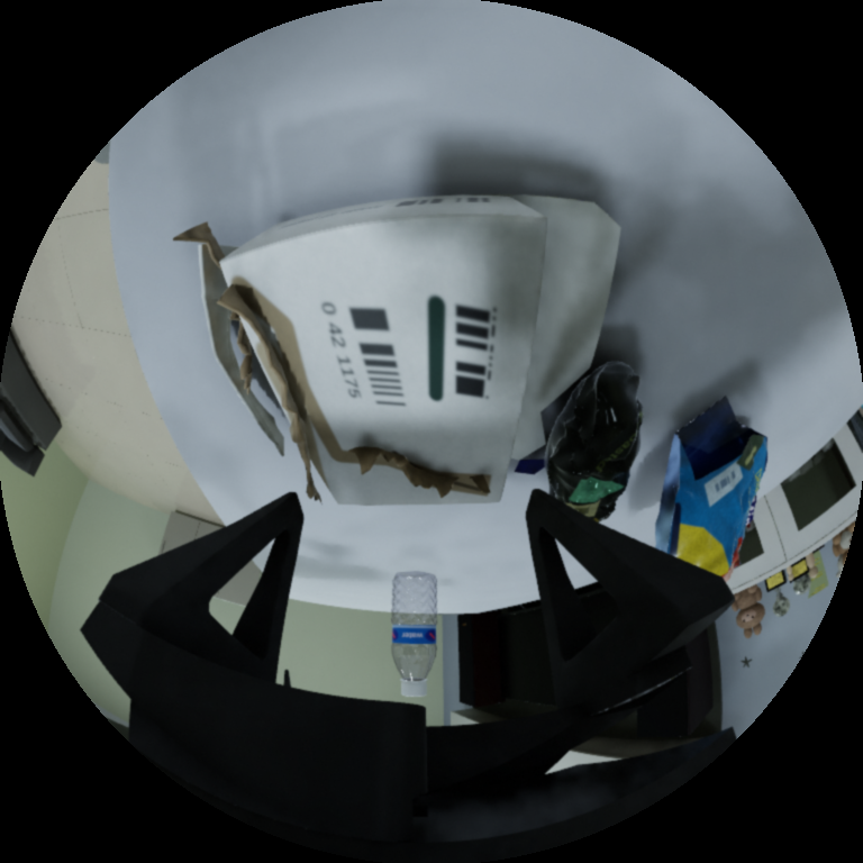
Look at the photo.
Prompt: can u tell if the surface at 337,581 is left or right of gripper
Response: Going by the photo, left.

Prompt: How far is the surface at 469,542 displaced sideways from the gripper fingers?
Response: Best guess: 4.3 cm right.

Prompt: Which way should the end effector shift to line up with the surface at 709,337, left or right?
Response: Looks like right.

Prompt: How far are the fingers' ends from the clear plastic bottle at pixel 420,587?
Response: Distance is 27.6 cm.

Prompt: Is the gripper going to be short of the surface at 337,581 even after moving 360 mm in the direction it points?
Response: no

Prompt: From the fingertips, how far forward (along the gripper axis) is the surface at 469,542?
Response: 9.5 cm ahead.

